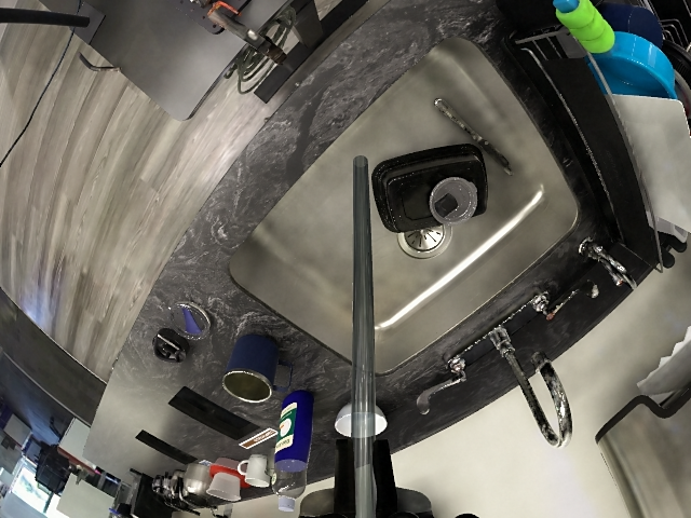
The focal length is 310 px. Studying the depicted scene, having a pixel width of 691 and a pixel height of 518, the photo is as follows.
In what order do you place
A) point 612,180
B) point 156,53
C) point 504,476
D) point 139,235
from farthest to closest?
point 139,235 > point 504,476 > point 156,53 > point 612,180

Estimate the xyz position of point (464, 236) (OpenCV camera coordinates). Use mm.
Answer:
(251, -47, 618)

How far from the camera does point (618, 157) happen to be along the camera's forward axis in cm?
25.6

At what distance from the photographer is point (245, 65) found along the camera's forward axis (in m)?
0.41

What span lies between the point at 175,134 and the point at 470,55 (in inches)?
49.38

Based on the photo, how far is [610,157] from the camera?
0.27m

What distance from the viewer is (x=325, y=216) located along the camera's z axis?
1.951ft

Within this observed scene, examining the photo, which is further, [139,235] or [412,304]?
[139,235]

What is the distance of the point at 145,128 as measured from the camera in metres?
1.13

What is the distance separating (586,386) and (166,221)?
168.3cm

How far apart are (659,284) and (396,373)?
56.2 centimetres

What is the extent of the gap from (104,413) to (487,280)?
4.233 feet

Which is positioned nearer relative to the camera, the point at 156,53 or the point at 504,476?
the point at 156,53

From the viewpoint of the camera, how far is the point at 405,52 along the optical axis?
330 millimetres

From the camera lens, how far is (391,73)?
34.5 cm

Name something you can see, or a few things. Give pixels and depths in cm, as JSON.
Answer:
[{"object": "blue dish soap bottle", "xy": [289, 423], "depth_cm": 55.9}, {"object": "black dish rack", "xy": [608, 150], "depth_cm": 26.8}, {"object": "tap lever handle", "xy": [425, 407], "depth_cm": 51.8}, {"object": "blue travel mug", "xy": [249, 363], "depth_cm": 48.0}, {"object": "straw", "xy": [361, 335], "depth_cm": 13.4}]

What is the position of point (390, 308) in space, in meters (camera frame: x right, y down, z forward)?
(0.104, 0.114, 0.704)

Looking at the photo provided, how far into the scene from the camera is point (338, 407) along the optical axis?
670mm
